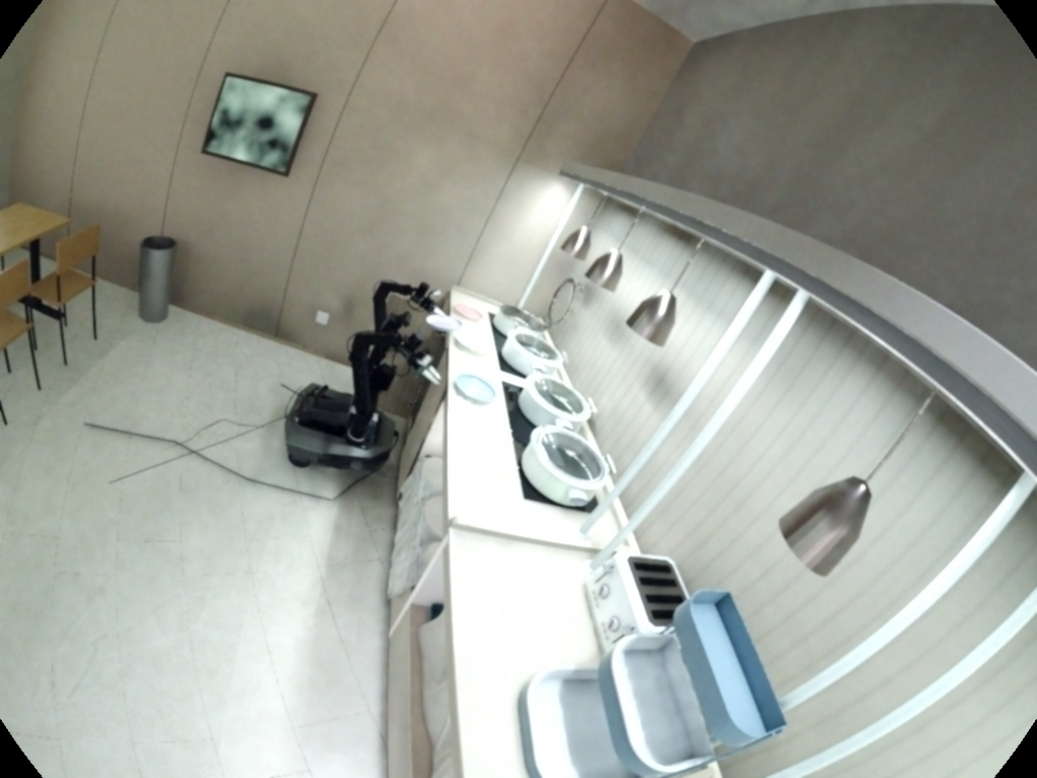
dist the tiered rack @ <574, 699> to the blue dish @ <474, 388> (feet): 4.4
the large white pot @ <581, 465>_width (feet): 1.0
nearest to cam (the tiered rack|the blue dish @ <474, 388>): tiered rack
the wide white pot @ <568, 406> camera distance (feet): 6.2
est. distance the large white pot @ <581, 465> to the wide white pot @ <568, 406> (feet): 1.3
